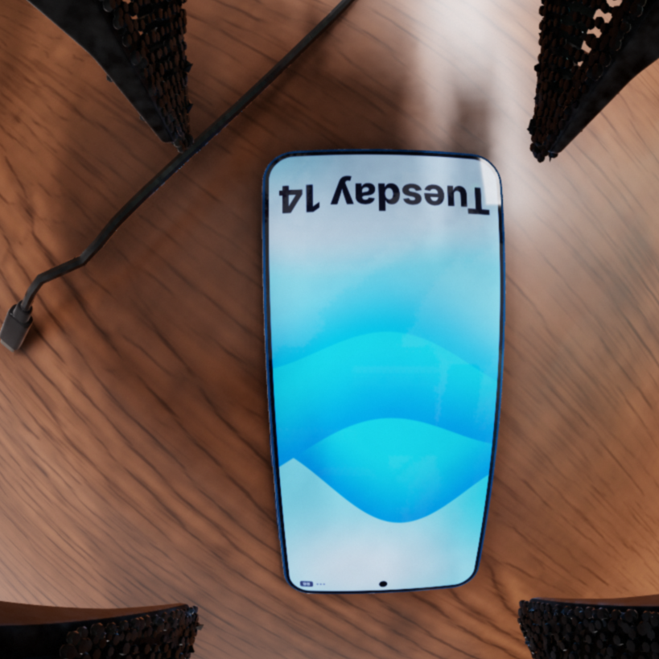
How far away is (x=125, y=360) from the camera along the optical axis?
0.433ft

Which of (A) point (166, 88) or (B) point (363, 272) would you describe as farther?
(B) point (363, 272)

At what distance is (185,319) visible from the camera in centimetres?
12.9

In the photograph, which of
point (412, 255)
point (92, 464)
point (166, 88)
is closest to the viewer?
point (166, 88)

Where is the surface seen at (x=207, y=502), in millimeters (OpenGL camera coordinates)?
(-47, -65, -136)

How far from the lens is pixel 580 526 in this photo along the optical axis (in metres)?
0.13

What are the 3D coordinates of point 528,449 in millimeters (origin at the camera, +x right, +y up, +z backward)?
(74, -44, -129)

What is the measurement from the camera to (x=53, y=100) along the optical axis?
12.3 centimetres

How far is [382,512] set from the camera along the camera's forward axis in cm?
12.4

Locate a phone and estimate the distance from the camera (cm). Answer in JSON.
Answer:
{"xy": [371, 443], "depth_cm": 12.2}

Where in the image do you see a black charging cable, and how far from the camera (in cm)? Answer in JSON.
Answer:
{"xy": [219, 122], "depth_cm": 10.8}

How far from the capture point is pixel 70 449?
13.7 cm

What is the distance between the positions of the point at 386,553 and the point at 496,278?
0.10m

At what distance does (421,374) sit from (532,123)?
83 mm

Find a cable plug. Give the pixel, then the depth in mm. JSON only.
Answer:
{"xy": [14, 319], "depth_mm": 115}

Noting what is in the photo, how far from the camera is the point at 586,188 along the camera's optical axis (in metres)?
0.12

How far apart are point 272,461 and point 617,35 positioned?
15.0cm

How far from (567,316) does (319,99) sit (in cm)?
11.5

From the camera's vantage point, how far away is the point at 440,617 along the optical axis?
0.14 metres

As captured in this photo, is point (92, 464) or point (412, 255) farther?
point (92, 464)
